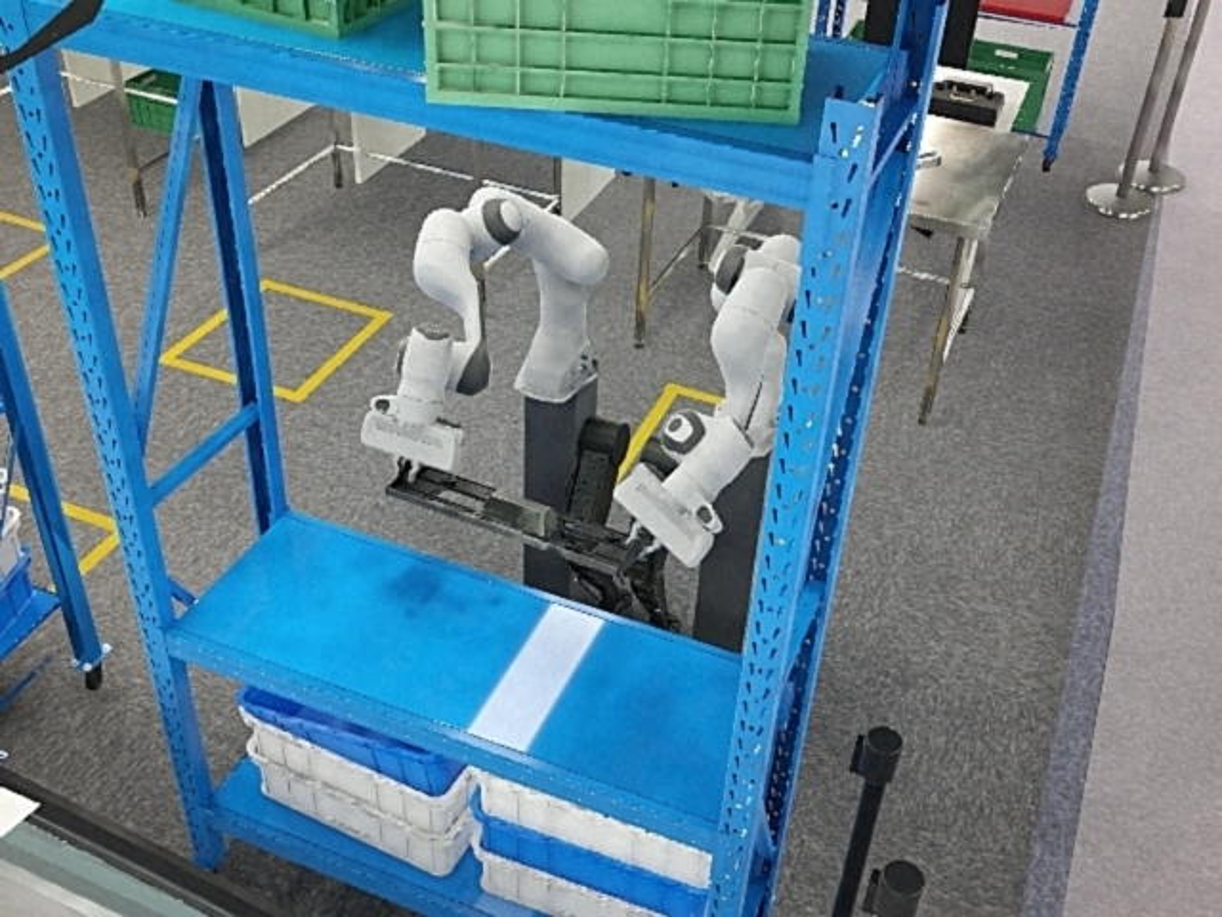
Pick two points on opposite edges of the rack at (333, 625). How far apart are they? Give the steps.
Actual size ≈ 128.4 cm
Edge pixels: (101, 458), (858, 458)
Apparent size = 858 − 101 = 757 px
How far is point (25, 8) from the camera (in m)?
1.786
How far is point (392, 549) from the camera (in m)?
2.722
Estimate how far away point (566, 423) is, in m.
3.292
